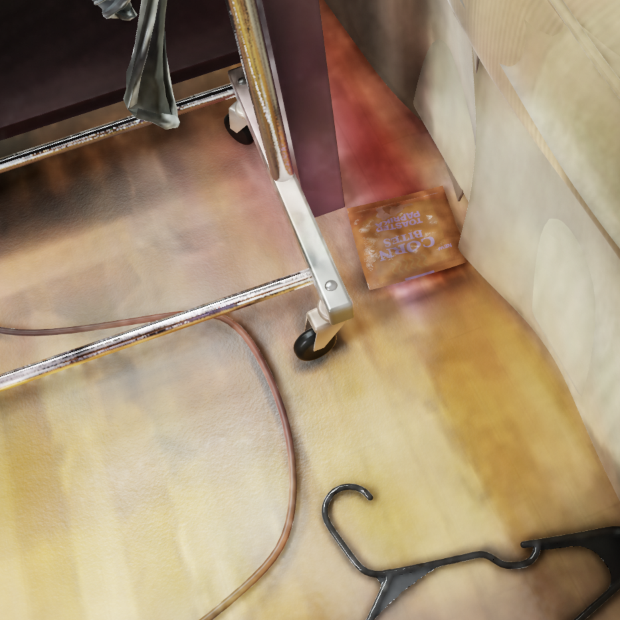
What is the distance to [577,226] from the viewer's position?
0.58 metres

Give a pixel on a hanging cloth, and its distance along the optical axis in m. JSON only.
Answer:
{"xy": [149, 88], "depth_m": 0.387}

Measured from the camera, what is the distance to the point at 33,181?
98.7 centimetres

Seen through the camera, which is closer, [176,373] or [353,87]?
[176,373]

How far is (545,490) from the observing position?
0.70 m

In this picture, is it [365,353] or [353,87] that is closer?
[365,353]

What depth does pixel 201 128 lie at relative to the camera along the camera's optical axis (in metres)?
1.00

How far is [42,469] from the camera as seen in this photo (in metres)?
0.78

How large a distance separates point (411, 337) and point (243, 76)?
1.227ft

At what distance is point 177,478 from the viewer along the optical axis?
75.3cm

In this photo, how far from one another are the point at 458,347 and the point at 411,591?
0.26m

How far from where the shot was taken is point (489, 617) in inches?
25.58

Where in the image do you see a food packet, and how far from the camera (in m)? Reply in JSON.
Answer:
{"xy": [385, 251], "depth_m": 0.829}

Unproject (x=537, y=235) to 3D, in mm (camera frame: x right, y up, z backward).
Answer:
(215, 70, -669)

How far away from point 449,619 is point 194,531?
0.868 feet

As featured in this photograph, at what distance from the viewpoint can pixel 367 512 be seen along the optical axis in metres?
0.71

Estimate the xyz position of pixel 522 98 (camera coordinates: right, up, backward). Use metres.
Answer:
(0.139, 0.139, -0.465)

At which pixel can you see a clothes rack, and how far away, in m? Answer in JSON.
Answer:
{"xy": [325, 320], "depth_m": 0.732}

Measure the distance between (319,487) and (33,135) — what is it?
26.38 inches

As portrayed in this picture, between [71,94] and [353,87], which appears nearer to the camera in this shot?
[71,94]
